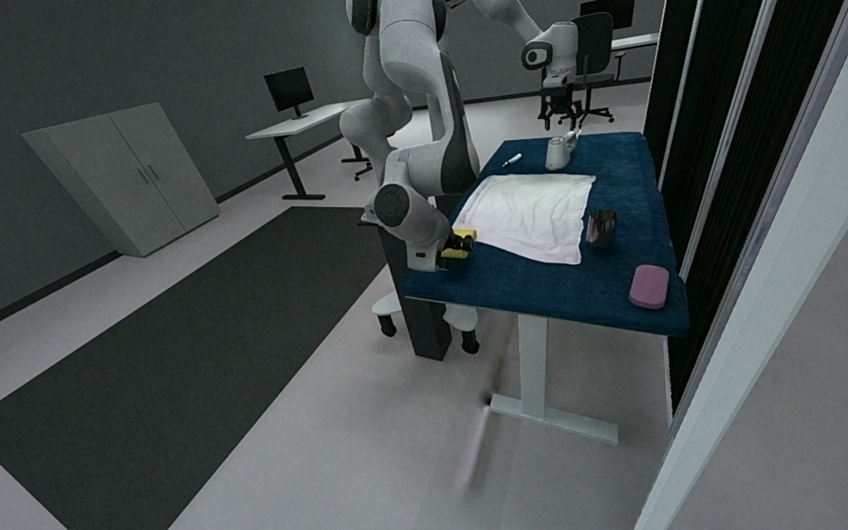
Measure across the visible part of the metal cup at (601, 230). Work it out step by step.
Real size ≈ 10.0 cm
Edge pixels: (600, 248), (603, 209)
Apparent size = √((603 − 600)² + (248 − 209)²) = 39 px
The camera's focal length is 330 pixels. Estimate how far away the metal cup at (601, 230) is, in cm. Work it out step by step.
Distance = focal length × real size ÷ apparent size = 330 × 10.0 ÷ 39 = 84.6 cm
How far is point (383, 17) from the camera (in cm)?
61.9
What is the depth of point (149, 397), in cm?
168.8
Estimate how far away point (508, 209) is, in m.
1.09
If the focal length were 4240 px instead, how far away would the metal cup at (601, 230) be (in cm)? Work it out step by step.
Distance = focal length × real size ÷ apparent size = 4240 × 10.0 ÷ 39 = 1087.2 cm
